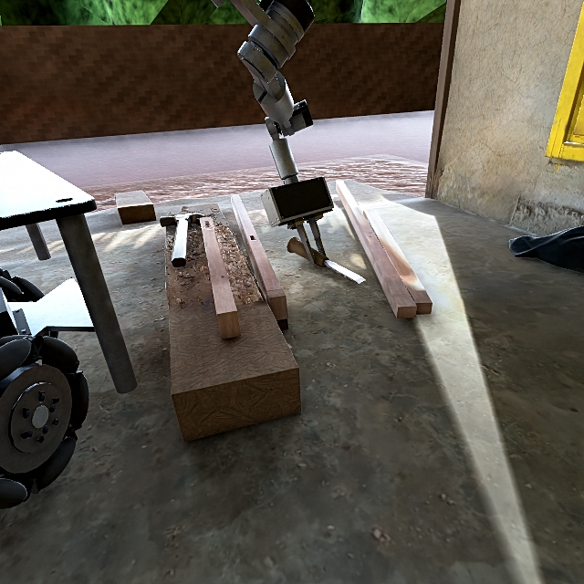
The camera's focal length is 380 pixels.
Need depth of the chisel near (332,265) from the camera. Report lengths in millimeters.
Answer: ~842 millimetres
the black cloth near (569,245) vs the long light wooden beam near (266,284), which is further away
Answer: The black cloth
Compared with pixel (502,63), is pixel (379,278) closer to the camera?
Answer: Yes
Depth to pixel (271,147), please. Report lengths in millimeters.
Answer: ~843 millimetres
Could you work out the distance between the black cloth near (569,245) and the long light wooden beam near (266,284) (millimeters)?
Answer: ~720 millimetres
